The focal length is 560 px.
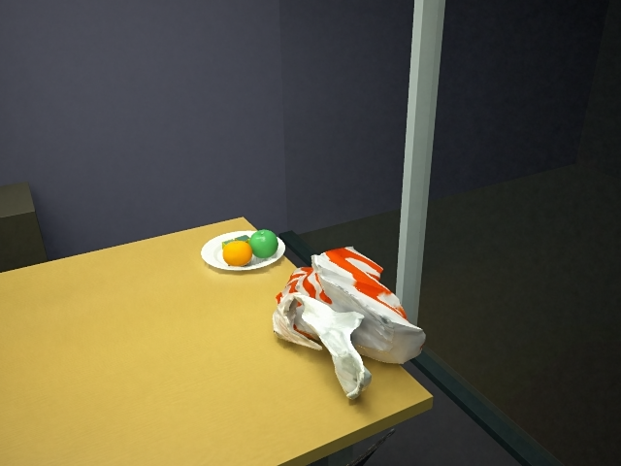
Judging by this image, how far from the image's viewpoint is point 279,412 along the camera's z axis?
1.003 metres

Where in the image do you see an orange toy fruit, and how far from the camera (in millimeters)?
[234,250], 1426 millimeters

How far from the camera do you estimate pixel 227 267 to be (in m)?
1.440

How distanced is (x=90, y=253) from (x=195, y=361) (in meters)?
0.597

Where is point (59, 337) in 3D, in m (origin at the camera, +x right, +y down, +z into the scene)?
(-0.541, 0.225, 1.212)

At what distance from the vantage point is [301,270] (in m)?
1.299

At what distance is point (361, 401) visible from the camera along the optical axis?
40.30 inches

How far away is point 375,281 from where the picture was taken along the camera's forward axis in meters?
1.122

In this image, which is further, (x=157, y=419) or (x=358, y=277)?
(x=358, y=277)

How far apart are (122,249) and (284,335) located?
0.659 m

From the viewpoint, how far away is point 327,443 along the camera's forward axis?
93.8 cm

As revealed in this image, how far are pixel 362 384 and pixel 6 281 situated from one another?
39.17 inches

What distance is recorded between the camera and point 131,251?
1557mm

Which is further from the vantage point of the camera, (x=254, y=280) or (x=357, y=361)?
(x=254, y=280)

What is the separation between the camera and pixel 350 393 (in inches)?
39.15

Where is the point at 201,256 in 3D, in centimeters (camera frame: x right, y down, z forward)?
(-29.6, 6.5, 152.5)

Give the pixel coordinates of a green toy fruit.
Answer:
(264, 241)

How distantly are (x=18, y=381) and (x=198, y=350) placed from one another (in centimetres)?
34.4
